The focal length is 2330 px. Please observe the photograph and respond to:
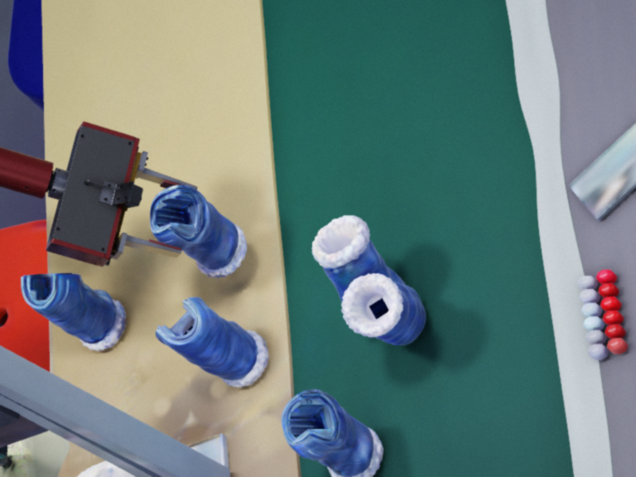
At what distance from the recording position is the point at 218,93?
3.130 metres

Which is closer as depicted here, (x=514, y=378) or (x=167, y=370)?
(x=514, y=378)

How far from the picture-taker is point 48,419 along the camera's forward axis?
259.8 cm

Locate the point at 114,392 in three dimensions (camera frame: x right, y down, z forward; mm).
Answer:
(-265, 200, 3037)

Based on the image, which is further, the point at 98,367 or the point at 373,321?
the point at 98,367

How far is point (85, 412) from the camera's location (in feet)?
8.628

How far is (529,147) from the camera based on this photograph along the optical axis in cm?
282.1

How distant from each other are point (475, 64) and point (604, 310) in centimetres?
40.8

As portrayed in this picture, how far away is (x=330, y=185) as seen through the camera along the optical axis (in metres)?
2.971

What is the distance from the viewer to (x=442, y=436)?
2.737 metres

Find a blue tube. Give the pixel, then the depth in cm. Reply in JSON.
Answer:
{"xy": [310, 425], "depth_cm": 271.5}

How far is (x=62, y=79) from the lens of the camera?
3308 millimetres

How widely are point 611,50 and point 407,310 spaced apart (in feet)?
1.329

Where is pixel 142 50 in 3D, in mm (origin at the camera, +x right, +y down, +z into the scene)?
(-244, -262, 3240)

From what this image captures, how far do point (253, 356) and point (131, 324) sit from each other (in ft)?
0.782

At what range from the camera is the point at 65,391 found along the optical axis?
2606 millimetres

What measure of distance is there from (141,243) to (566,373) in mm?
550
